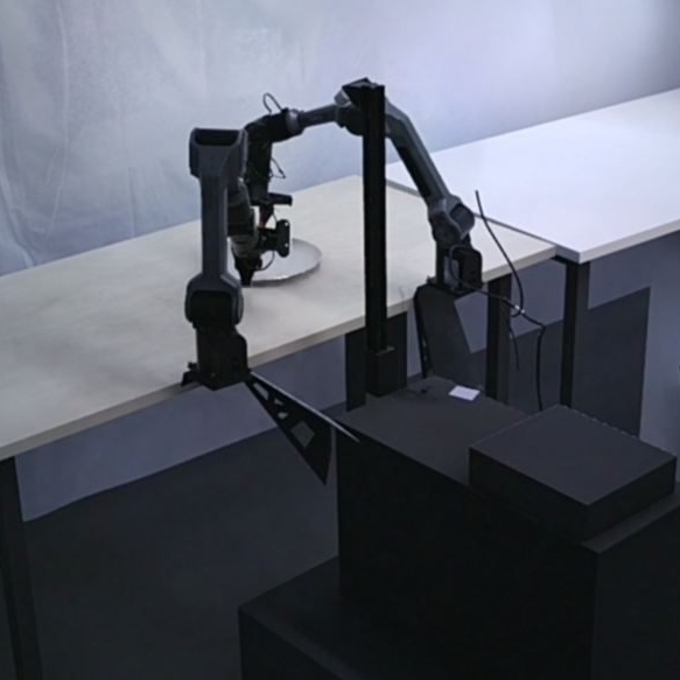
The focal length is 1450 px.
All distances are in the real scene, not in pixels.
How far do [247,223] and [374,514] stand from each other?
23.61 inches

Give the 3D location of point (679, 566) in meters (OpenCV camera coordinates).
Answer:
(0.576, 0.384, 2.455)

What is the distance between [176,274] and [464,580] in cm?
99.2

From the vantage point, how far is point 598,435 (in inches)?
96.82

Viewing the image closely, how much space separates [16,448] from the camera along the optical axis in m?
2.456

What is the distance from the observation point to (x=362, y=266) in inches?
123.65

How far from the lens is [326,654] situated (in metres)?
2.679

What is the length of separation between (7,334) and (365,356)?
71.6cm

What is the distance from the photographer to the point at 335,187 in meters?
3.631

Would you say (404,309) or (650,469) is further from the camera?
(404,309)

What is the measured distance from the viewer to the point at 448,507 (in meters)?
2.511

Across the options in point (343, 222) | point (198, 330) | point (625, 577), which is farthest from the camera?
point (343, 222)

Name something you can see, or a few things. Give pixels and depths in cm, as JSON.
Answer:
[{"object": "dark flat box", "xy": [582, 481], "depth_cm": 232.3}]

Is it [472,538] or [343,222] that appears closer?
[472,538]

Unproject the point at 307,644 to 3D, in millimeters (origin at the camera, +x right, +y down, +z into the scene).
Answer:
(-61, 570, 2709)

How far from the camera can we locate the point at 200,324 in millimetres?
2570

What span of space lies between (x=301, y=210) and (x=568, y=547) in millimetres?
1409

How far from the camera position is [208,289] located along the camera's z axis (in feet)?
8.371
